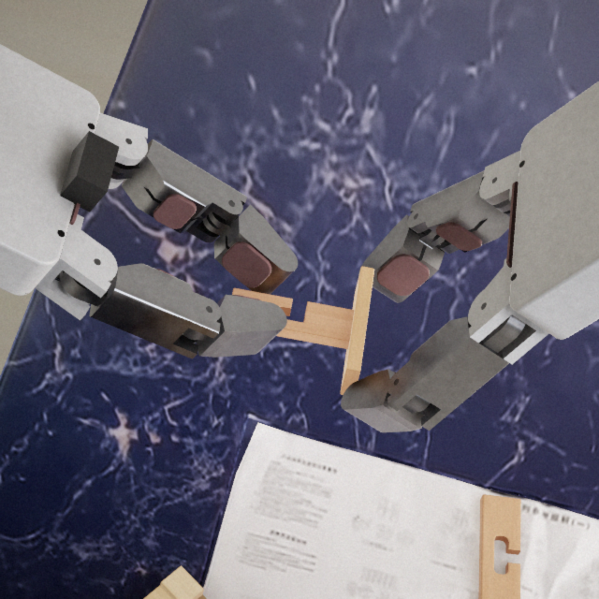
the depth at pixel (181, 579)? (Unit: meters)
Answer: 1.39 meters
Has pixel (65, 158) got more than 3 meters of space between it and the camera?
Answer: no
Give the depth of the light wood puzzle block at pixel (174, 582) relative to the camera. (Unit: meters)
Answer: 1.39 meters
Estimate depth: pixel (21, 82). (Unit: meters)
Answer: 1.32 meters
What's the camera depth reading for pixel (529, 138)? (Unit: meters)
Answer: 1.32 meters
